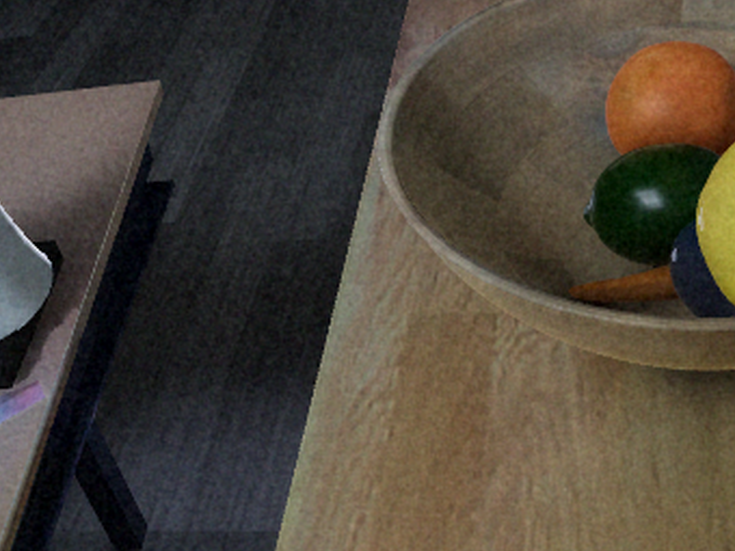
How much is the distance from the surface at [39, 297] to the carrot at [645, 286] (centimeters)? 53 centimetres.
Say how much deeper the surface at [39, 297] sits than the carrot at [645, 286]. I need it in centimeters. 34 centimetres.
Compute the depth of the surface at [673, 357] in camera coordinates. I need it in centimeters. 45 centimetres.
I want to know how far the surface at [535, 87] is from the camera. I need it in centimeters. 65 centimetres.
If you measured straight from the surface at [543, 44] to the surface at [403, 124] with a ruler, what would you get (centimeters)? 13 centimetres.
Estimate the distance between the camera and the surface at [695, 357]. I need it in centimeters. 44 centimetres.
